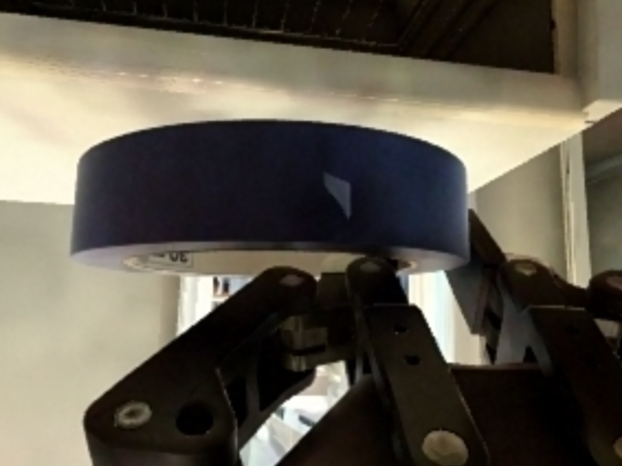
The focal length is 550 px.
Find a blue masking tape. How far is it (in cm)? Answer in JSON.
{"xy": [339, 196], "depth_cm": 9.8}
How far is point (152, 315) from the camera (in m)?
1.697
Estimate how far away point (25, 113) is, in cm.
22.0
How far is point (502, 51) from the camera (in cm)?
26.4
